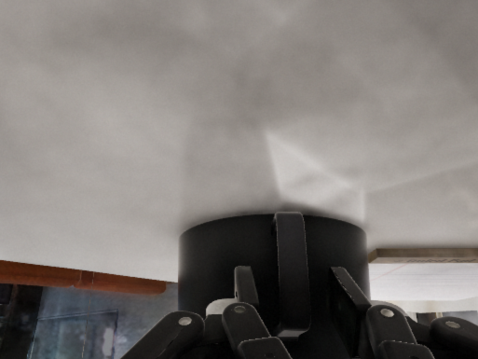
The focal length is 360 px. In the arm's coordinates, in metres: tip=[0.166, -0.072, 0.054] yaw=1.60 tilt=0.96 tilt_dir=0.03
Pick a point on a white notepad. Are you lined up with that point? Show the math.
White notepad: at (472, 263)
Spot straight below the gripper: (285, 225)
Gap right in the picture ≈ 0.165 m
Gap up in the picture ≈ -0.111 m
Picture right, in the arm's axes = (cos(yaw), sin(yaw)) = (cos(1.60), sin(1.60)) = (-0.029, 1.000)
Picture up, in the arm's axes = (-sin(yaw), cos(yaw)) = (-1.000, -0.029)
Move = gap right · picture right + gap up · picture up = 0.165 · (-0.029, 1.000) + (-0.111) · (-1.000, -0.029) = (0.106, 0.168) m
New position = tip + move = (0.166, -0.072) + (0.106, 0.168) = (0.272, 0.096) m
Distance to move = √(0.106² + 0.168²) = 0.199 m
Lined up (within 0.02 m)? 0.199 ≥ 0.02, so no
